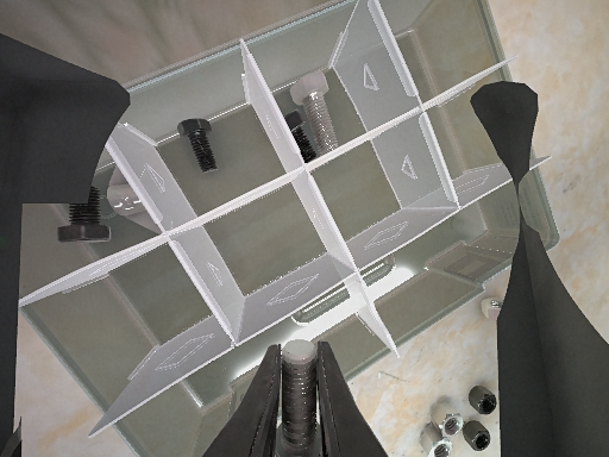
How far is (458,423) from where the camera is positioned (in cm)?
19.6

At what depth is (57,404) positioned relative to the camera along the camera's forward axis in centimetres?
14.5

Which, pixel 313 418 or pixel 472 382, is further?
pixel 472 382

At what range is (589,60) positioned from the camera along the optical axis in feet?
0.67

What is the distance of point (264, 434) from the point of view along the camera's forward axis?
0.06m

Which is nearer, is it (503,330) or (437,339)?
(503,330)

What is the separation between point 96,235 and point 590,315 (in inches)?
18.31

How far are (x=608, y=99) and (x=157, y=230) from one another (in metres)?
0.44

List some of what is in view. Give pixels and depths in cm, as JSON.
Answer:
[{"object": "black nut", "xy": [483, 394], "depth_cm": 20.1}, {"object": "black screw", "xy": [202, 151], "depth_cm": 13.5}, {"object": "silver screw", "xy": [316, 85], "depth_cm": 13.3}, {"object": "silver nut", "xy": [441, 449], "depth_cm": 20.0}]

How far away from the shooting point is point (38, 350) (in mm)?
141

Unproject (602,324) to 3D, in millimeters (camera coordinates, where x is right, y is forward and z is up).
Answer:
(338, 237, -109)

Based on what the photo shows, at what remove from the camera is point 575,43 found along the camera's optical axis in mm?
200

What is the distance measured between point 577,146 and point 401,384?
0.965 feet

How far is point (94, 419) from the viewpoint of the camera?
150mm

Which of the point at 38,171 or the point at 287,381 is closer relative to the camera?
the point at 38,171

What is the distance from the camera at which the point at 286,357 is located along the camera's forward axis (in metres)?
0.09

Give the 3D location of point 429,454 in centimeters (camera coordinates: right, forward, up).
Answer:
(11.6, 19.2, -20.7)

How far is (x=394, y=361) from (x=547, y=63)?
313 mm
